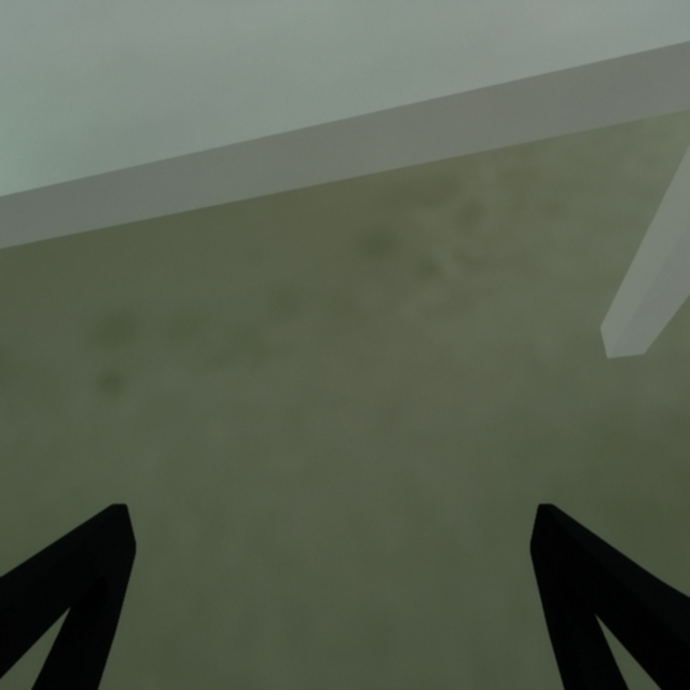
Camera-to-pixel [357, 78] range? Answer in a sentence.

The depth is 7.8 in.

Which one is closer up, pixel [646, 4] or pixel [74, 173]? Answer in a sentence.

Pixel [646, 4] is in front.

Please estimate how far pixel [622, 689] lies from pixel [74, 173]. Tell me briefly.

Roughly 9.3 in.

Is it pixel [622, 689] or pixel [431, 17] that's farther from the camera? Tell me briefly.

pixel [431, 17]

Depth of pixel [77, 132] from the viewer? Tell me briefly.

Looks like 8.9 in.

Tell me how far into the scene pixel [95, 118] sits, measured from the camera. Tell me briefly.

Looks like 8.9 in.

Estimate the true distance between pixel [77, 132] and pixel [431, 17]. Tell me briefly.

Around 5.9 in.

